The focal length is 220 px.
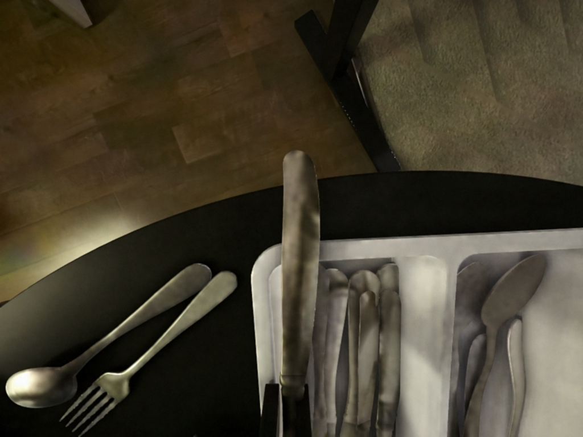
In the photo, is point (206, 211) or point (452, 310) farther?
point (206, 211)

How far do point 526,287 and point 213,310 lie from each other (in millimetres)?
218

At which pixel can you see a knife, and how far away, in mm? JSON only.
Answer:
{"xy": [300, 240], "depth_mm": 94}

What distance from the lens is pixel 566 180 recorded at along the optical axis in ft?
2.855

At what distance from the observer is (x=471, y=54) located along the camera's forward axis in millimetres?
809

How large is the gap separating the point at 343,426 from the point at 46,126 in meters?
1.301

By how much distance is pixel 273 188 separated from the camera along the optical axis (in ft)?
0.480

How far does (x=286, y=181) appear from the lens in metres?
0.091

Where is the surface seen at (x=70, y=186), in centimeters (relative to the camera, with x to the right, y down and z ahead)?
(-88.4, -12.7, 86.2)

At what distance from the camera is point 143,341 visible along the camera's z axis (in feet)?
0.521

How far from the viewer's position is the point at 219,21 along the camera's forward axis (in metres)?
0.795

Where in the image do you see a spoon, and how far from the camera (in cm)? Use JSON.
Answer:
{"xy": [21, 387], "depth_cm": 14.1}

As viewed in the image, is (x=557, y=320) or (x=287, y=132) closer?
(x=557, y=320)

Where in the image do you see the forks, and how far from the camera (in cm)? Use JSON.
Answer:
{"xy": [119, 391], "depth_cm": 16.1}

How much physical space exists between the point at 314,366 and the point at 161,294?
0.383 feet

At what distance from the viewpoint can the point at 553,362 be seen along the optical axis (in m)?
0.138

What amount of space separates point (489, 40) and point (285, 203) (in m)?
1.223

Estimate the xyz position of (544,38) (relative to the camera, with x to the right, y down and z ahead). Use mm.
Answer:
(945, -673, 805)

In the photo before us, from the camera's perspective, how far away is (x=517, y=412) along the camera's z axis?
151 mm

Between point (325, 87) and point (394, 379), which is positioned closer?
point (394, 379)
